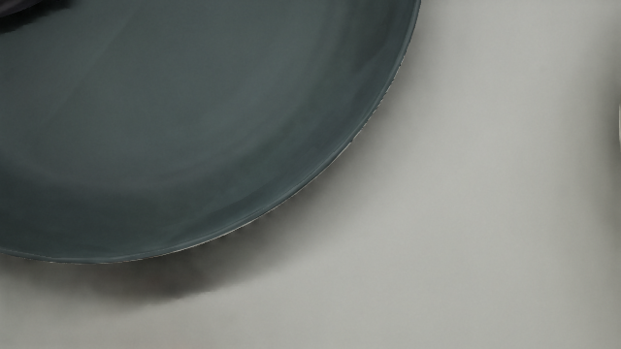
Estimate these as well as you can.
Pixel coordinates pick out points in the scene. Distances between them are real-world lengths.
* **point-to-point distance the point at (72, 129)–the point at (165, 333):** 9cm
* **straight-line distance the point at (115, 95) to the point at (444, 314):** 16cm
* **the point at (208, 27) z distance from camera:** 27cm
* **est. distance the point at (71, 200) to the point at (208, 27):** 9cm
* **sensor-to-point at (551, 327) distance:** 25cm
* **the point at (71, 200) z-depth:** 26cm
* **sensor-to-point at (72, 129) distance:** 27cm
